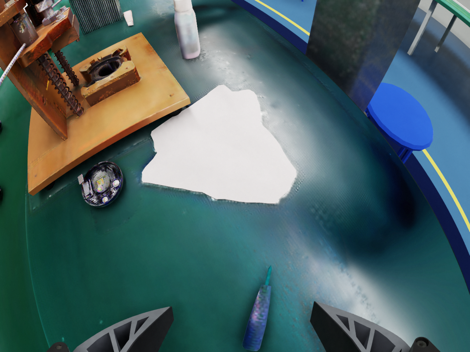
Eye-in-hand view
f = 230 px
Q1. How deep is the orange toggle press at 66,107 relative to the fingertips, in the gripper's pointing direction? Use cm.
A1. 10.1 centimetres

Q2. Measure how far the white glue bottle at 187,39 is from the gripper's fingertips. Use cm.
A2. 27.0 centimetres

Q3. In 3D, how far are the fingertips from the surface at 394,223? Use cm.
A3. 14.5 centimetres

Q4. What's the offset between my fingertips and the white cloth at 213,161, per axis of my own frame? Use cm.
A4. left: 2.1 centimetres, up: 8.3 centimetres and forward: 8.1 centimetres

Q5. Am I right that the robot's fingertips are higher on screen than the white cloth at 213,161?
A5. no

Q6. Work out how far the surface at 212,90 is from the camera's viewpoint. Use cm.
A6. 22.3 centimetres

